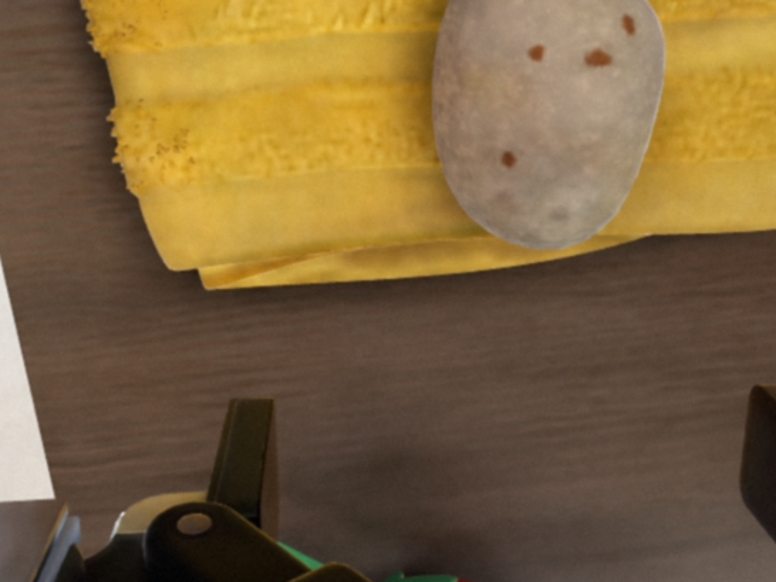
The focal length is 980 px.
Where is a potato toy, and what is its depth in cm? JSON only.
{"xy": [570, 130], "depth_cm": 16.5}
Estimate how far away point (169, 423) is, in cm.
25.1
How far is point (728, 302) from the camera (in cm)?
24.1
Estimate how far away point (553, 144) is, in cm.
16.6
